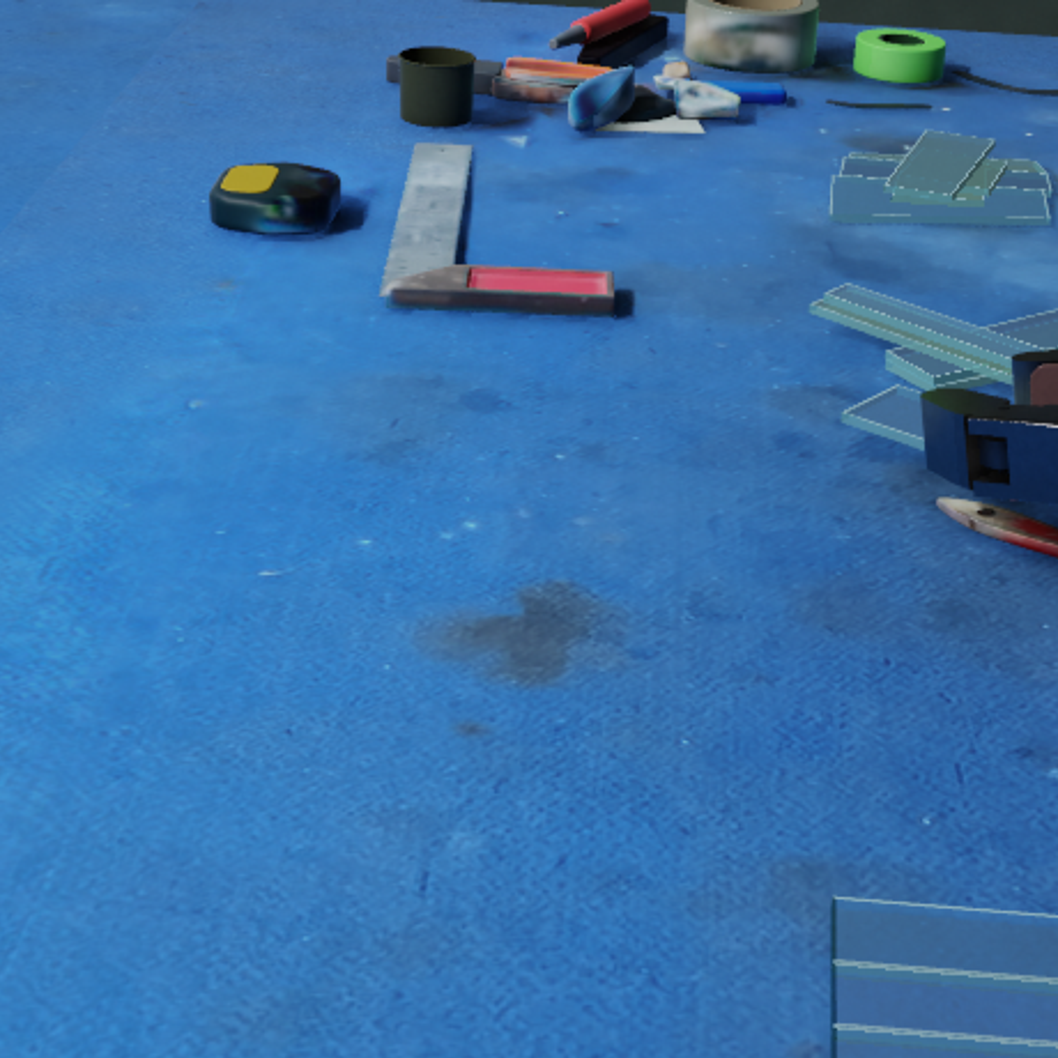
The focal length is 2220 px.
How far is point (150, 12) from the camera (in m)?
1.77
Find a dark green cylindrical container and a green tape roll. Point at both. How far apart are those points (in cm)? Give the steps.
Dark green cylindrical container: at (449, 104), depth ≈ 152.6 cm
Green tape roll: at (888, 51), depth ≈ 171.2 cm
Difference across the image ≈ 32.6 cm
Depth difference = 171.2 − 152.6 = 18.6 cm
Distance = √(difference across the image² + depth difference²) = √(32.6² + 18.6²) = 37.5 cm
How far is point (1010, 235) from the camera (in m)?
1.40
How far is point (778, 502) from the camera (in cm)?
102.3
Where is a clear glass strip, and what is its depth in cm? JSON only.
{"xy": [1056, 1015], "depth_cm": 68.8}
